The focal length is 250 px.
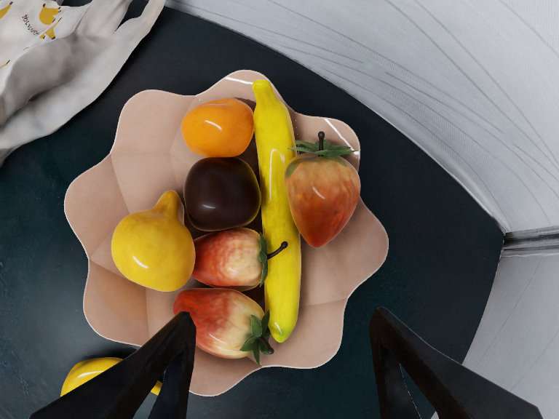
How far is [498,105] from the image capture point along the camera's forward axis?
17.8cm

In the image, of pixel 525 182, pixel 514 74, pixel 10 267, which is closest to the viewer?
pixel 514 74

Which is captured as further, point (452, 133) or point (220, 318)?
point (452, 133)

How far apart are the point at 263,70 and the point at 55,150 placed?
267 mm

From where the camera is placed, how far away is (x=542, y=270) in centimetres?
23.7

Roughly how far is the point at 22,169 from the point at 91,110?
124 mm

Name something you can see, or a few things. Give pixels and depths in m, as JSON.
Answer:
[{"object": "yellow fruit", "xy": [151, 255], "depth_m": 0.137}, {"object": "orange fruit", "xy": [231, 126], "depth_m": 0.165}, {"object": "red strawberry", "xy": [335, 201], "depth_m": 0.160}, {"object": "red fruit", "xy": [232, 332], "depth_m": 0.149}, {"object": "dark fruit", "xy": [208, 188], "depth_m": 0.166}]

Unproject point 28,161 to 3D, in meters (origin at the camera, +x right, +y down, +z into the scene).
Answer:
(-0.310, -0.059, 0.195)

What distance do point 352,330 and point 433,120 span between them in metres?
0.267

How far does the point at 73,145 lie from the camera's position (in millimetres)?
211

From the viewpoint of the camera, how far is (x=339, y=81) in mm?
297

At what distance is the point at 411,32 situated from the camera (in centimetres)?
17.8

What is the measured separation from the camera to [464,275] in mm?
278

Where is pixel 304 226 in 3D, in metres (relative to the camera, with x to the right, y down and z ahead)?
(0.018, 0.012, 0.178)

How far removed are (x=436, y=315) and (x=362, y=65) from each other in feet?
1.064

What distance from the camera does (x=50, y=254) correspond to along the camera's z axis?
0.190 m

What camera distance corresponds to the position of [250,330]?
0.508ft

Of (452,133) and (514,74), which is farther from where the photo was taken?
(452,133)
